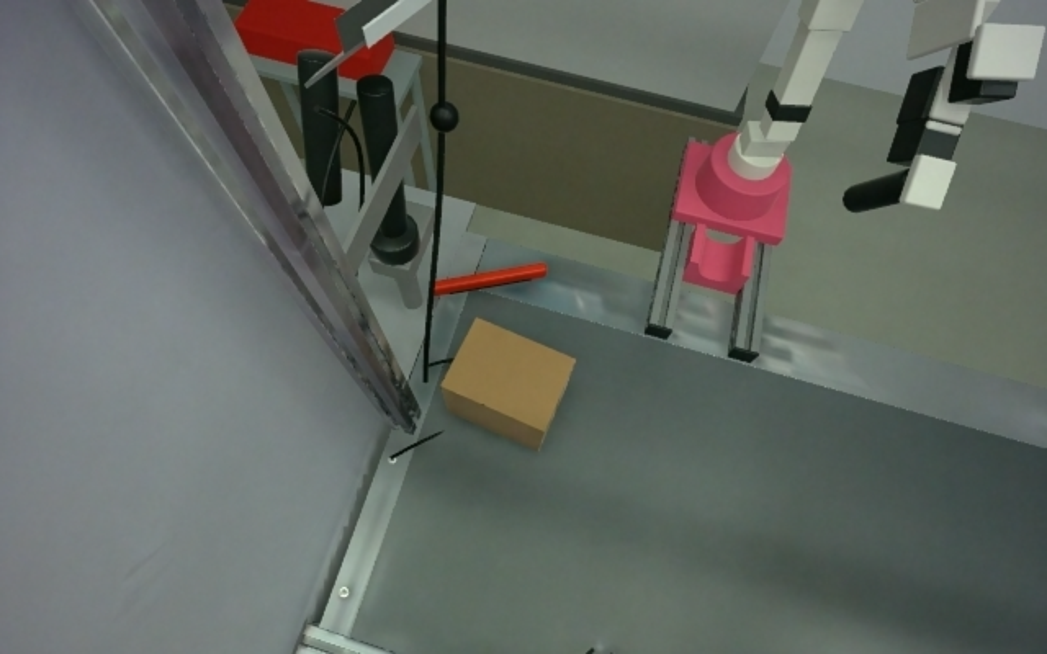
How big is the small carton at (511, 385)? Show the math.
Real size ~ 11.7 cm
Endpoints: (453, 360), (557, 405)
Size in the image = sqrt((557 - 453)**2 + (405 - 360)**2) = 113 px
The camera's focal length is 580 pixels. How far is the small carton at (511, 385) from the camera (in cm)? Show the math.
Depth = focal length * real size / size in the image = 580 * 11.7 / 113 = 60.1 cm
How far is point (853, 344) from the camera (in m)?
0.738
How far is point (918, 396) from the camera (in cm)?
71.3
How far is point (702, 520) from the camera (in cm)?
64.4
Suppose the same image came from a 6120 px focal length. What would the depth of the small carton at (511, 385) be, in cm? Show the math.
Depth = focal length * real size / size in the image = 6120 * 11.7 / 113 = 633.7 cm
